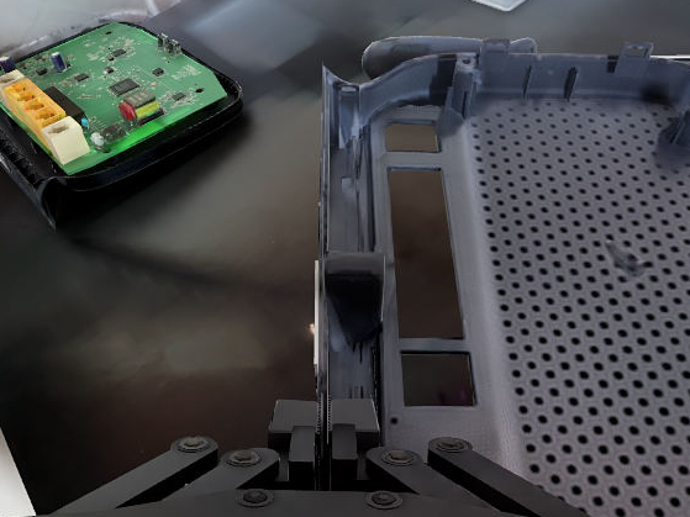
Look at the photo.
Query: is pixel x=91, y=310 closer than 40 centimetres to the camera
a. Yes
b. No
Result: a
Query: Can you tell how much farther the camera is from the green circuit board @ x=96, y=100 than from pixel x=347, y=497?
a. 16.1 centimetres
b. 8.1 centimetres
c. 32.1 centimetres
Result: c
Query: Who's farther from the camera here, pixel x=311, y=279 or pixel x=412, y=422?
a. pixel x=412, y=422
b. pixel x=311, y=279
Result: b
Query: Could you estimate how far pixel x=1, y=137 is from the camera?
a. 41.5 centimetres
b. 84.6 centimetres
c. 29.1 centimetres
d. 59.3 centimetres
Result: a
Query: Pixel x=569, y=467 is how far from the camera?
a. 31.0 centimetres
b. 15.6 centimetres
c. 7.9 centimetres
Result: b
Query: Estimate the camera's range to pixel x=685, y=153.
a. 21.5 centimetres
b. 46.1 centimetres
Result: a
